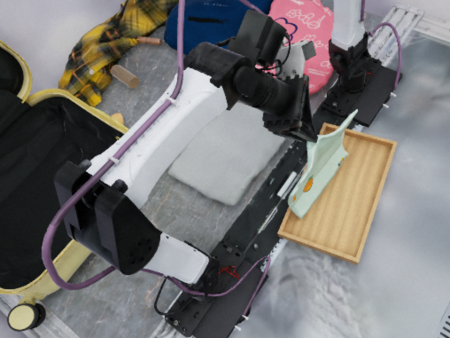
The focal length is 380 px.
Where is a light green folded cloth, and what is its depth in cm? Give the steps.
Pixel: (330, 146)
Endpoints: (289, 206), (348, 116)
Apparent size = √((348 − 289)² + (206 − 116)²) = 108 px
Real size ≈ 21.7 cm
Distance = focal length × real size ÷ apparent size = 380 × 21.7 ÷ 108 = 76.4 cm
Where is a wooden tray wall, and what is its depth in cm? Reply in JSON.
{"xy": [367, 228], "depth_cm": 80.1}
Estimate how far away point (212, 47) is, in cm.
50.0
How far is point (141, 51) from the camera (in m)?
1.159
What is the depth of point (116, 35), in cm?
112.4
